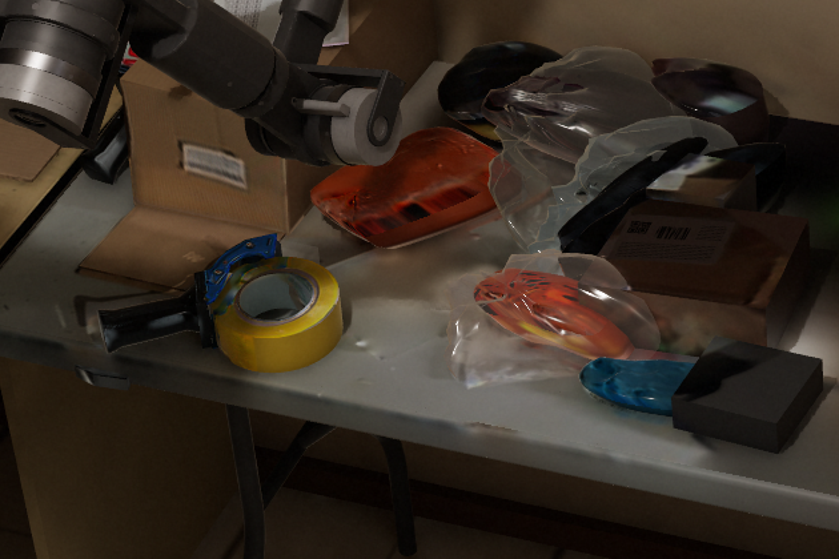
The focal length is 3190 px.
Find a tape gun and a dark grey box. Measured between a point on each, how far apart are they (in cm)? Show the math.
Tape gun: at (249, 292), depth ≈ 337.2 cm
Dark grey box: at (725, 401), depth ≈ 314.9 cm
Difference across the image ≈ 48.9 cm
Depth difference = 337.2 - 314.9 = 22.3 cm
Distance = sqrt(difference across the image^2 + depth difference^2) = sqrt(48.9^2 + 22.3^2) = 53.7 cm
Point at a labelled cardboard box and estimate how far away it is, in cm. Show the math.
Pixel: (733, 265)
Opposite edges: (617, 270), (801, 293)
Span in the image = sqrt((801 - 617)^2 + (293 - 270)^2) = 185 px
Actual span ≈ 19.8 cm
Distance = focal length * actual span / span in the image = 3190 * 19.8 / 185 = 341.4 cm
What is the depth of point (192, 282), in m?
3.455
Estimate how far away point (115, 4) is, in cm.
282.4
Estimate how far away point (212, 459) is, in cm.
421.7
